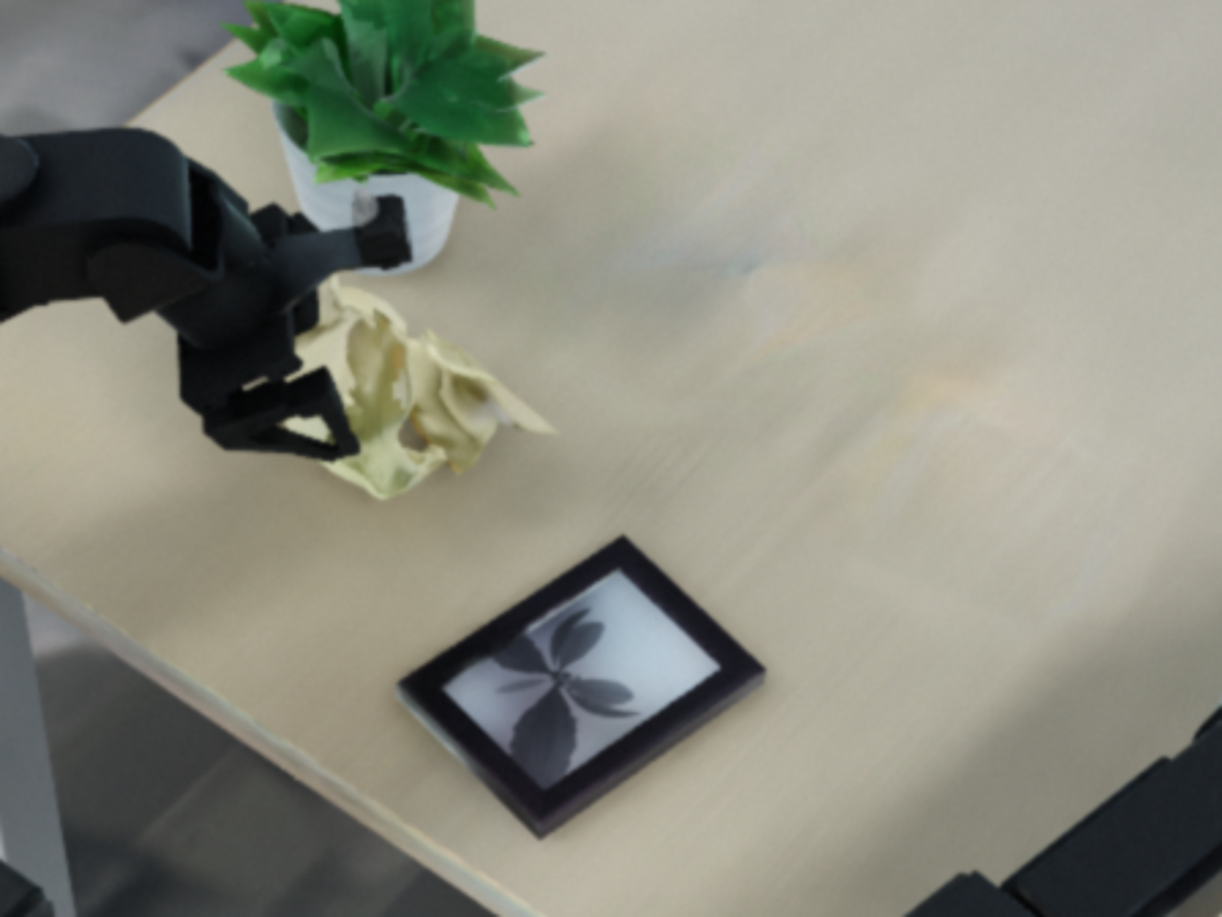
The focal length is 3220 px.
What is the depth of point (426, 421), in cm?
171.5
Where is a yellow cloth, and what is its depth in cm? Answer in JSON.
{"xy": [385, 356], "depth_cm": 164.7}
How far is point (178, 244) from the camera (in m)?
1.53
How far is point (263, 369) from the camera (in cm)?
158.2
